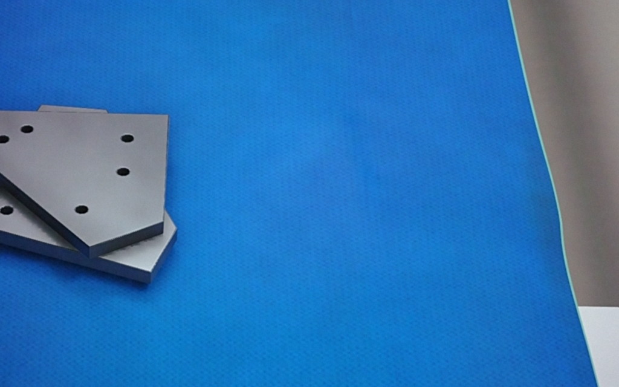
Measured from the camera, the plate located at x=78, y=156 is 625 mm away.
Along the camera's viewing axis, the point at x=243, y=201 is 635 mm out.
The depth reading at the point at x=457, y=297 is 608 mm.
